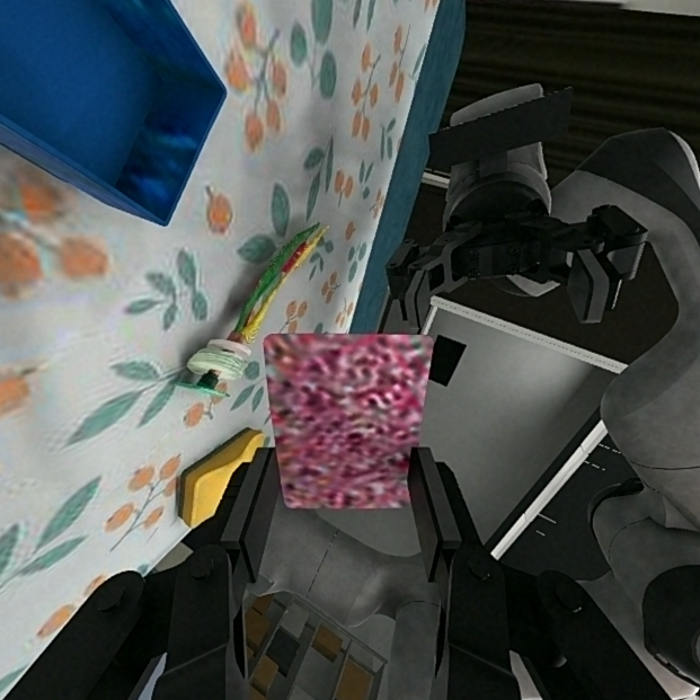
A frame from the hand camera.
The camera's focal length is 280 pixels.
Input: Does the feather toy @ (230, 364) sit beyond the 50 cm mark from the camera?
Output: no
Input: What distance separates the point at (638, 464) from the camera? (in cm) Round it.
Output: about 31 cm
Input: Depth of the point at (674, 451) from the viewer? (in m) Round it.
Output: about 0.28 m
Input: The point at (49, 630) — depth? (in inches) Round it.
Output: about 8 in
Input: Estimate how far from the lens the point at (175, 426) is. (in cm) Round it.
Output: about 24 cm
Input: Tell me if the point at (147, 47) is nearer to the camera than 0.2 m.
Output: yes
